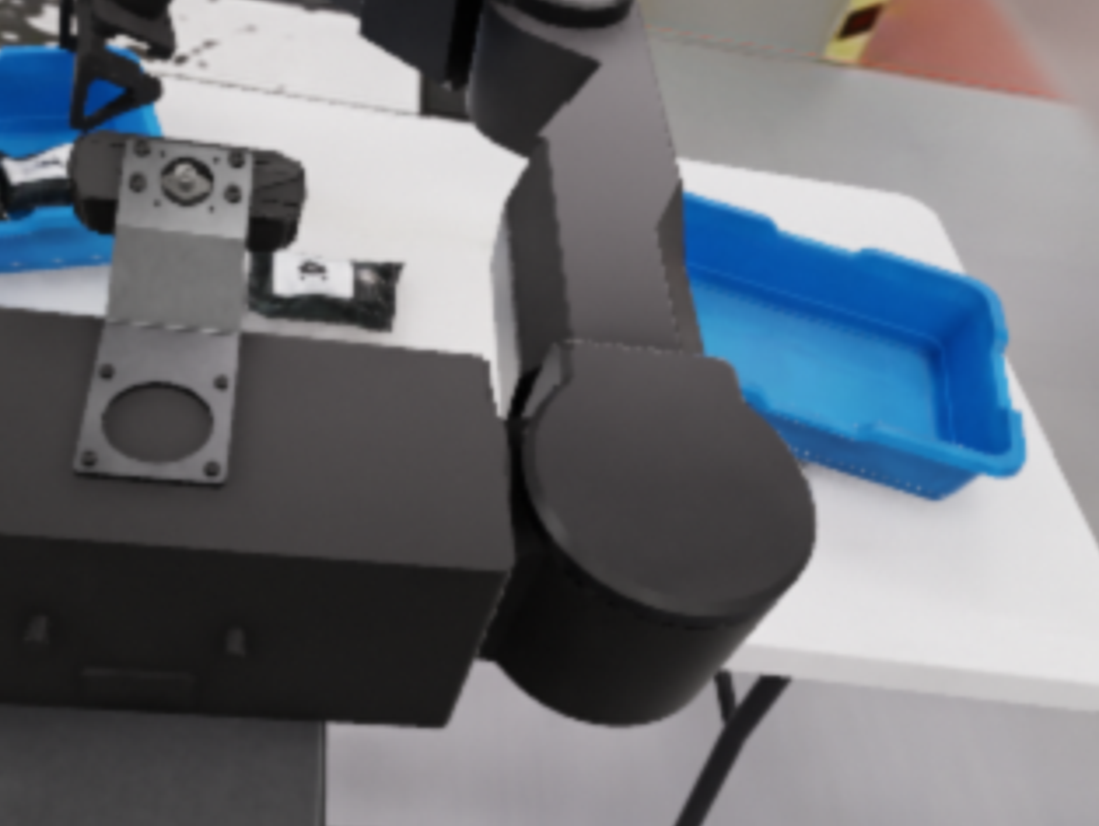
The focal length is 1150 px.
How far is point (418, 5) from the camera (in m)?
0.718
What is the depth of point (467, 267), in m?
1.012
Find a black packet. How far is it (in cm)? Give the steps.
Pixel: (372, 285)
Edges: (248, 281), (395, 297)
Size in the image = √((395 - 248)² + (297 - 281)²) = 148 px
Actual size ≈ 12.0 cm
Distance from the camera = focal length × actual size / size in the image = 1150 × 12.0 / 148 = 93.2 cm
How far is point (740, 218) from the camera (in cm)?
100.6
